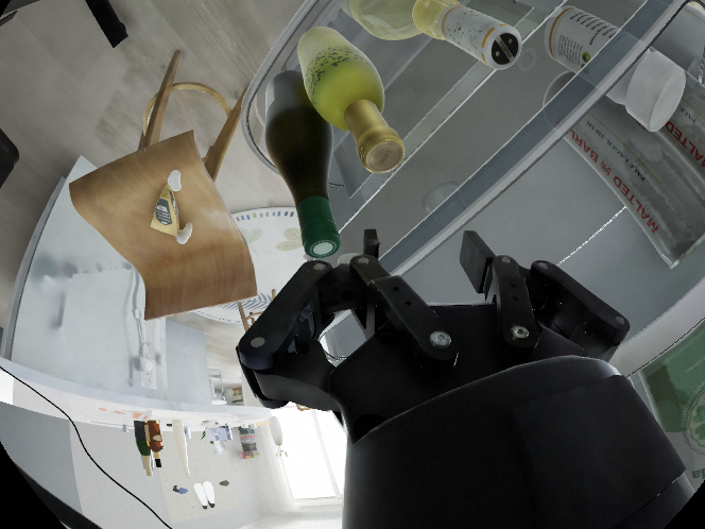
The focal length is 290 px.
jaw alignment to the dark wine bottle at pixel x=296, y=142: Left by 0.093 metres / up by 0.052 metres.
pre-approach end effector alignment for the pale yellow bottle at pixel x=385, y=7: Left by 0.014 metres / up by 0.170 metres.
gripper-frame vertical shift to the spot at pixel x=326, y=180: Up by 0.020 metres.
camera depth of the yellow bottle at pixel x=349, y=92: 0.203 metres.
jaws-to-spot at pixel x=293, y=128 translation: Left by 0.098 metres / up by 0.065 metres / forward by 0.115 metres.
